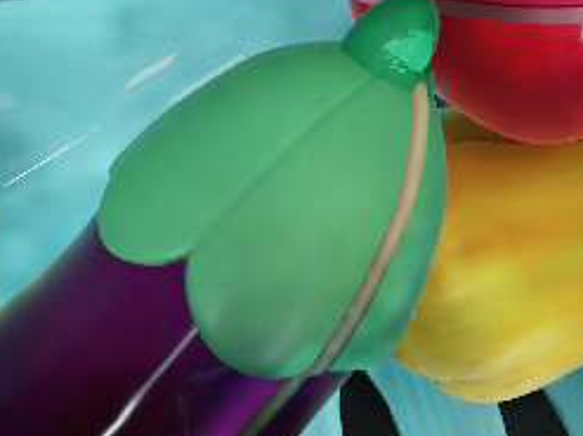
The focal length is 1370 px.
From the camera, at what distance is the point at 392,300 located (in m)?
0.121

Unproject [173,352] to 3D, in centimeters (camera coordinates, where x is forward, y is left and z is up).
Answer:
(11.8, 1.0, -1.2)

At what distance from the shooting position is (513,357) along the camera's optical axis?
0.234 m

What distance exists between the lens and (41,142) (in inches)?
10.27

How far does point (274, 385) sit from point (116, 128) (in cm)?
14.8

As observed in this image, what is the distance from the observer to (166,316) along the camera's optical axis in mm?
118

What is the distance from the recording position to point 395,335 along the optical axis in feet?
0.407

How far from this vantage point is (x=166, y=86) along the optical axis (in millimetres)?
257

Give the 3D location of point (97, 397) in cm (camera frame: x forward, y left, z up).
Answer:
(12.0, 1.7, -1.6)

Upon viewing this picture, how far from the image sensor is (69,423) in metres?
0.121

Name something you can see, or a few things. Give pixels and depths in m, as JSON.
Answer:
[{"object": "purple eggplant", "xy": [185, 309], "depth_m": 0.118}, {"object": "red toy", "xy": [522, 81], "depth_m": 0.205}]

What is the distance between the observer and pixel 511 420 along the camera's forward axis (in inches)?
12.26

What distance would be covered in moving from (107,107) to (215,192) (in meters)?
0.145
